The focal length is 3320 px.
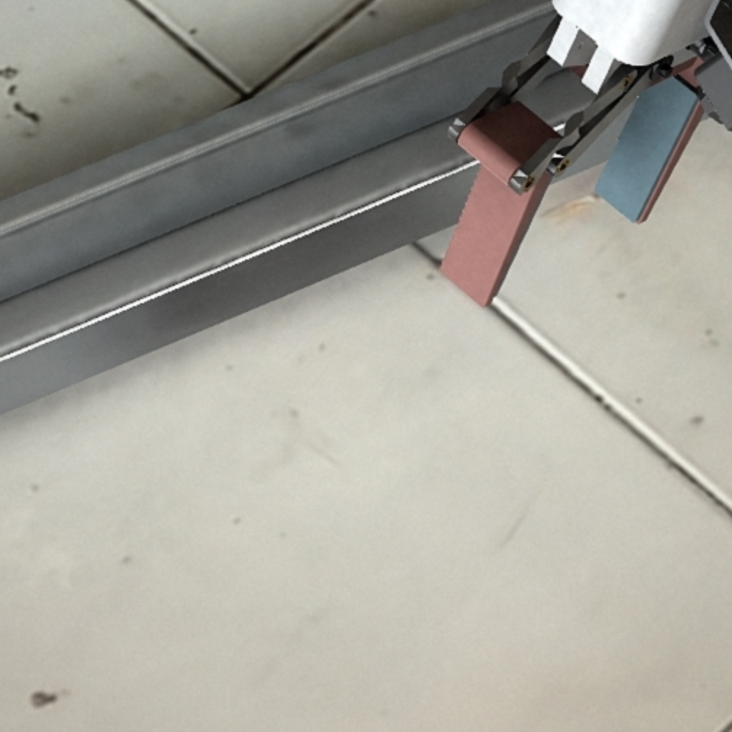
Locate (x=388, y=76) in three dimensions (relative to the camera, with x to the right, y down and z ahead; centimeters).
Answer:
(0.8, -10.5, 120.3)

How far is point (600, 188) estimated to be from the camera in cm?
116.7

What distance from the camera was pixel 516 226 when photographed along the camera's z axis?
42.41 inches

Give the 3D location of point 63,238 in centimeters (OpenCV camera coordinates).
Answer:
(-10.7, -4.5, 117.5)

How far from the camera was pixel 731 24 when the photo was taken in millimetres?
1051

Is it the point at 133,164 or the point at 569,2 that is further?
the point at 133,164

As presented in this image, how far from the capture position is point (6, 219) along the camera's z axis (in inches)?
46.52

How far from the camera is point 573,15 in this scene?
1042 millimetres

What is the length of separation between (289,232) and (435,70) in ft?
0.30

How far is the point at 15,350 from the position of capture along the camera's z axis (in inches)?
44.91

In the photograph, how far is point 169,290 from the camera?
1150 mm

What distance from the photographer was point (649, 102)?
1.14m

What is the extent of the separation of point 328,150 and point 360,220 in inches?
1.34

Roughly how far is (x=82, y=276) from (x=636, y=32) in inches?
9.13

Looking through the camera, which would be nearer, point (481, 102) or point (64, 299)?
point (481, 102)

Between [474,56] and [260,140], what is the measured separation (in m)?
0.09

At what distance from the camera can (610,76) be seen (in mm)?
1049

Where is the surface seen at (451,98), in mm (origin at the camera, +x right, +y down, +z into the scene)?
(31, -96, 1198)

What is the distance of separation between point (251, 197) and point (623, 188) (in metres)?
0.13
